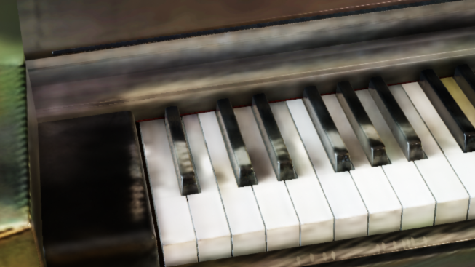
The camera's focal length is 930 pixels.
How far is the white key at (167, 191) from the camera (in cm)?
64.1
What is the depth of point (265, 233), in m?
0.630
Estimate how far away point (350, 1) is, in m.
0.697
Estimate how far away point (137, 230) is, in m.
0.618
